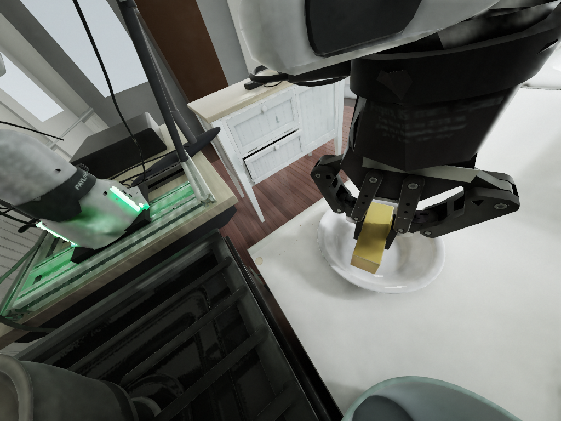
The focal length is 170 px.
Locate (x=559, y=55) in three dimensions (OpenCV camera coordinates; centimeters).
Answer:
(68.1, -37.8, 41.6)

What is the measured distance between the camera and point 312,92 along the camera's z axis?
111.3 cm

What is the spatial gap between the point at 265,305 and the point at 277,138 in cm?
110.9

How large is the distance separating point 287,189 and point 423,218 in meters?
1.604

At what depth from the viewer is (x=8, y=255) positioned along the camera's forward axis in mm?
702

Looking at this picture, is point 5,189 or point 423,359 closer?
point 423,359

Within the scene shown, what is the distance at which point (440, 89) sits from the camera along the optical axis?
0.065 metres

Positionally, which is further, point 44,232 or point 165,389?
point 44,232

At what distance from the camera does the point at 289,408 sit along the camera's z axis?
13.8cm

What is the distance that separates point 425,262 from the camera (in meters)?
0.186

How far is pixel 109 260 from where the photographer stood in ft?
1.337

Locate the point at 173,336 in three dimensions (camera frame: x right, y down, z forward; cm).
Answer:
(-15.4, 18.3, 24.6)

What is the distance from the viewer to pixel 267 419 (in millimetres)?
135

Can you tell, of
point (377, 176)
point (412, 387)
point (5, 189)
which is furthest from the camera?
point (5, 189)

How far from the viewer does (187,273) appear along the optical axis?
281 mm

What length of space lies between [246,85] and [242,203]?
1021mm

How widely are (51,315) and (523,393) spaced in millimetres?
764
